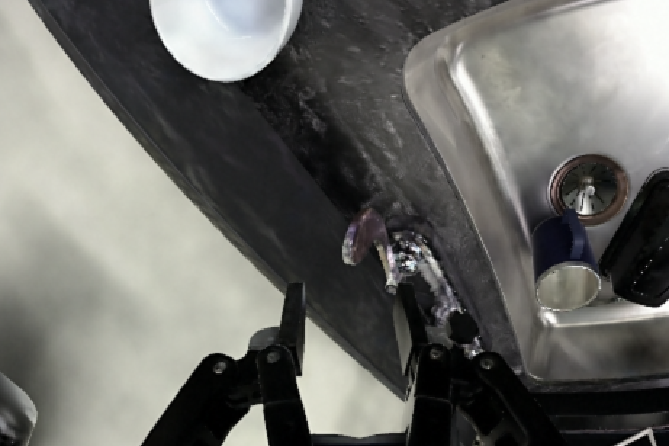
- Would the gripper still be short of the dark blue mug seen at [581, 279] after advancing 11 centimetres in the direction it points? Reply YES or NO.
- YES
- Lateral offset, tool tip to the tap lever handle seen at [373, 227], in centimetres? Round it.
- Close to 2 centimetres right.
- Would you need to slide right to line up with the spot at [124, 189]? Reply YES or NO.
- NO
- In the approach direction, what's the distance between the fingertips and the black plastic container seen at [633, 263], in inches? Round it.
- It's 4 inches.
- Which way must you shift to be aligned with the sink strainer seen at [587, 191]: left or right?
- I'd say right.
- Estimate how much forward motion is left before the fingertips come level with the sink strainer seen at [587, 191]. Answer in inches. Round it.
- I'd say 8 inches.
